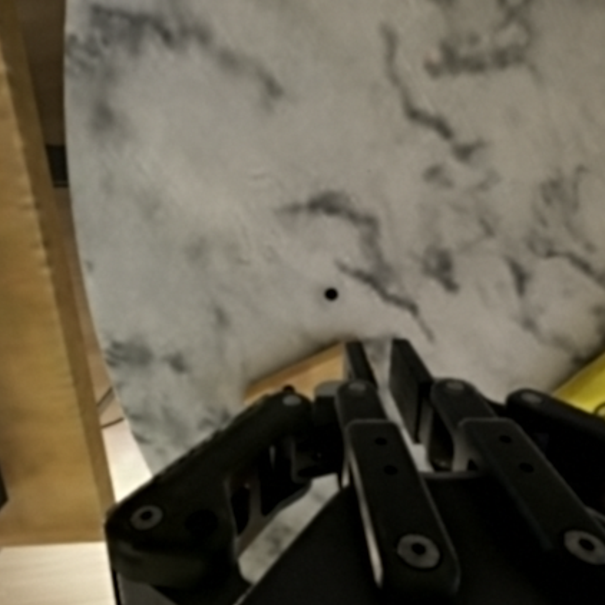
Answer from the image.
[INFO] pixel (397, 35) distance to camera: 21.7 cm.
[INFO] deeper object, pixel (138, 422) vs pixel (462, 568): Pixel (138, 422).
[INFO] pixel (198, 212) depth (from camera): 23.8 cm.
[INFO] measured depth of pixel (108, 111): 22.1 cm.
